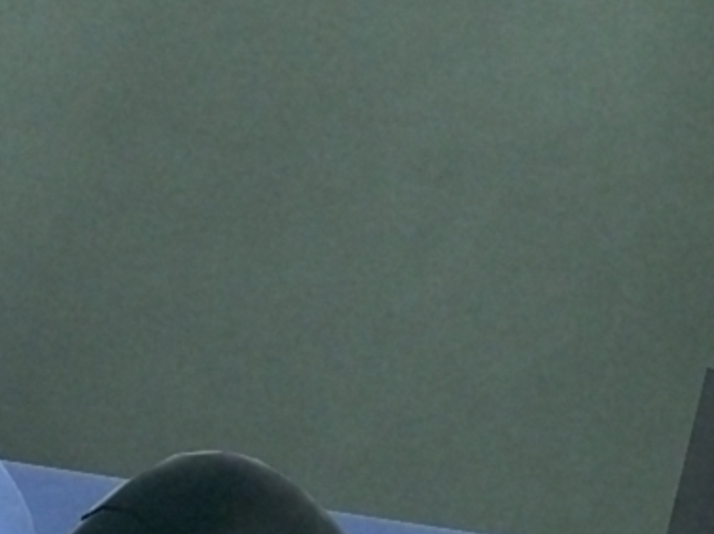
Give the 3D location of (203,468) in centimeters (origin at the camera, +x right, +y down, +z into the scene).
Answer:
(-2.1, 2.8, 43.9)

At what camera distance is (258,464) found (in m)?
0.46

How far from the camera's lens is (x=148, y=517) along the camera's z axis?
42.2 centimetres

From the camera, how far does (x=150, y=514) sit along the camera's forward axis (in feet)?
1.39

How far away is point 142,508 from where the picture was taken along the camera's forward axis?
1.389 ft

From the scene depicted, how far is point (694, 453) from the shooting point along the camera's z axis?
1.322 feet

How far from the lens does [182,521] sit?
0.43m

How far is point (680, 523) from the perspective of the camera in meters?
0.40

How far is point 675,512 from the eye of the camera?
1.304ft

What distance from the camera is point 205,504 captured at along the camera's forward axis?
432 millimetres
